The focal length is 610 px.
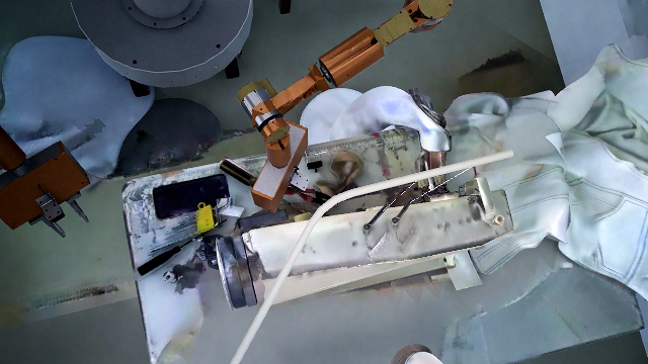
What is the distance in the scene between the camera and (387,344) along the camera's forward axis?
1.30 m

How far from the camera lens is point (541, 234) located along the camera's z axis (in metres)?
1.29

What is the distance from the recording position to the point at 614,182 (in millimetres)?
1335

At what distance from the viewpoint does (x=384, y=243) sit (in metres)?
1.07

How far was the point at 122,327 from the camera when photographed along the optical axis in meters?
2.01

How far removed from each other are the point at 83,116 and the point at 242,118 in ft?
1.71

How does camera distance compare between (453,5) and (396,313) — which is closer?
(396,313)

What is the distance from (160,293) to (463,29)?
5.104 ft

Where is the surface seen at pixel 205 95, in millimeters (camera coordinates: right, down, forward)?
(-417, -304, 2156)

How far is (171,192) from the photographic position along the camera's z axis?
1320 millimetres

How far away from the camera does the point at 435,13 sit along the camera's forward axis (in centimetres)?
100.6

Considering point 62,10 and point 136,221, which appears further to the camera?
point 62,10

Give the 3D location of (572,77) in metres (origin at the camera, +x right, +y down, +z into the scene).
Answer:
(0.906, -0.382, 2.241)

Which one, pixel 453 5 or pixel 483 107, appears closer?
pixel 483 107

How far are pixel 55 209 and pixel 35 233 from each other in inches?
41.72

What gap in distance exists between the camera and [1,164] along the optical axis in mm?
1025

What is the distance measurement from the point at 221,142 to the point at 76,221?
0.55m
